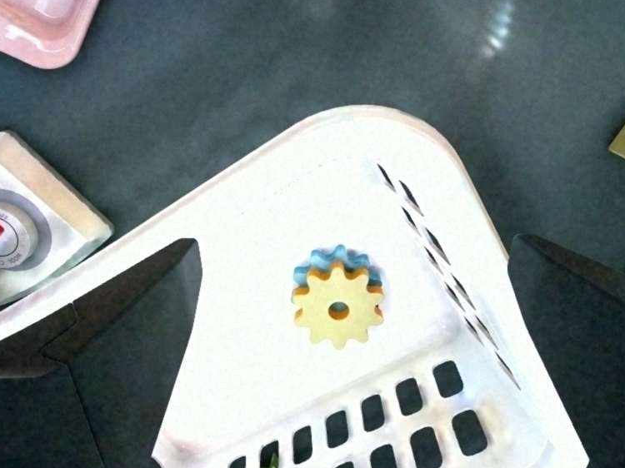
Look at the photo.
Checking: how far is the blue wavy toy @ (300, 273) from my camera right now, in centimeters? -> 27.7 centimeters
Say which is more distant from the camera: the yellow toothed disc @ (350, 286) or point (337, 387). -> point (337, 387)
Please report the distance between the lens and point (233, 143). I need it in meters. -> 0.265 meters
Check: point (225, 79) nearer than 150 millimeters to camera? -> no
